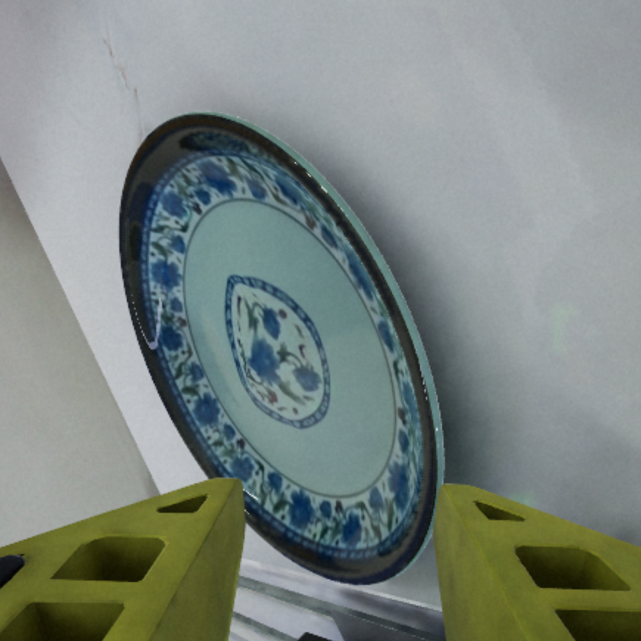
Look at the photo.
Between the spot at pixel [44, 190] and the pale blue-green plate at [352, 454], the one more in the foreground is the pale blue-green plate at [352, 454].
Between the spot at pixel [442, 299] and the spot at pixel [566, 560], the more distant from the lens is the spot at pixel [442, 299].
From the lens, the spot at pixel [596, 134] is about 8.5 centimetres away.
